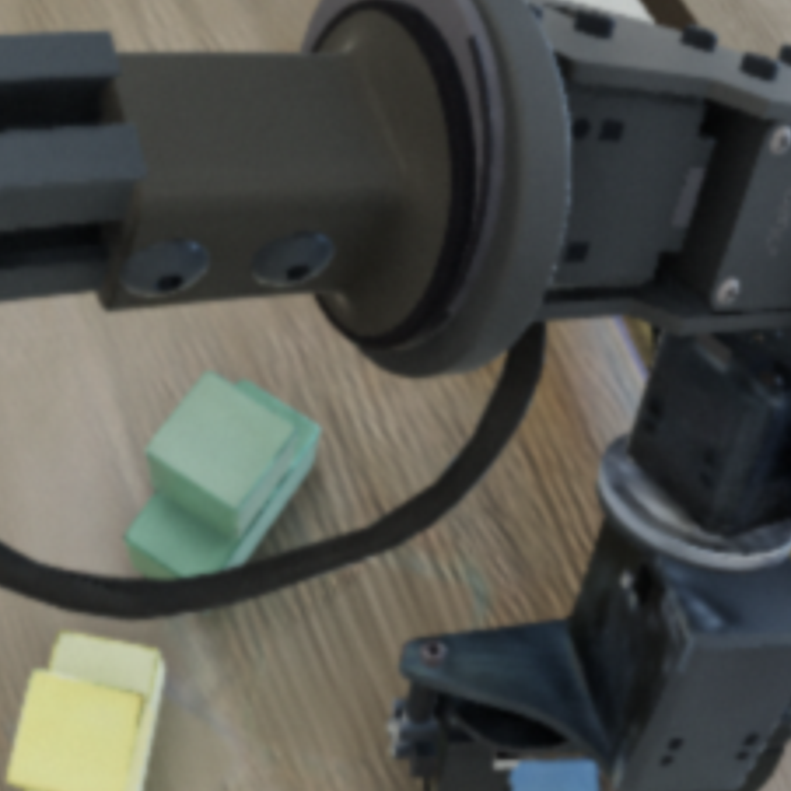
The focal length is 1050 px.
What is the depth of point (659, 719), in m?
0.178
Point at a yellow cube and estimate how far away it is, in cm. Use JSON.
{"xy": [54, 761], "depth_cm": 24.2}
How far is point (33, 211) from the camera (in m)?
0.089
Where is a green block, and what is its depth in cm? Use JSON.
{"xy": [225, 488], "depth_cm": 26.6}
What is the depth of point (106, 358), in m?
0.333
